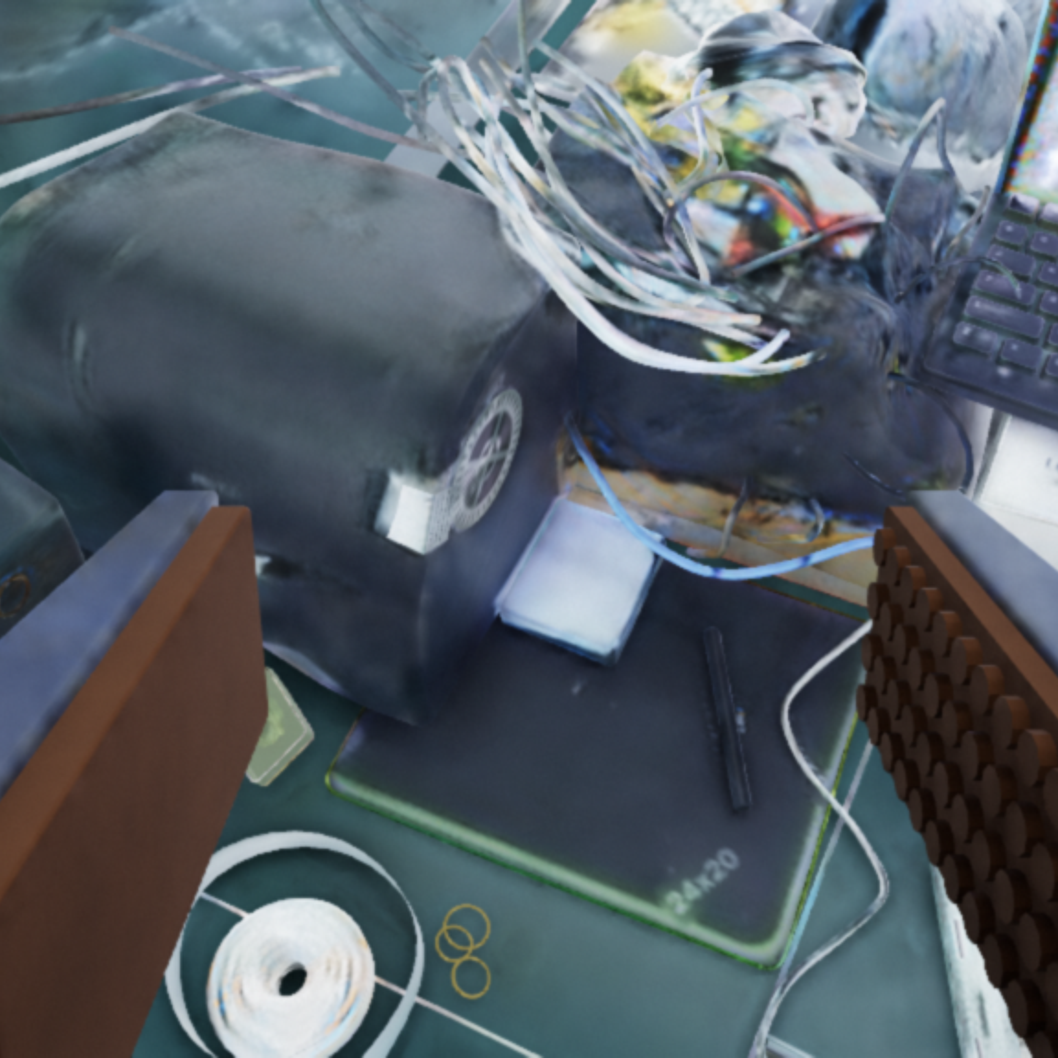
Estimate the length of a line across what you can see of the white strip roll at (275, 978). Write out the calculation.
True size ≈ 7.5 cm
Opposite edges: (208, 978), (374, 978)
Size in the image = 374 - 208 = 166 px
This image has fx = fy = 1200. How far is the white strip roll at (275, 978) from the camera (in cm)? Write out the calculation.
Depth = focal length × true size / size in the image = 1200 × 7.5 / 166 = 54.2 cm
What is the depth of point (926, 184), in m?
0.668
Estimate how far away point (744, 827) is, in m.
0.594
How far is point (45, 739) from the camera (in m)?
0.065
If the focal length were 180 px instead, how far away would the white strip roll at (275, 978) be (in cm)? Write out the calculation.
Depth = focal length × true size / size in the image = 180 × 7.5 / 166 = 8.1 cm
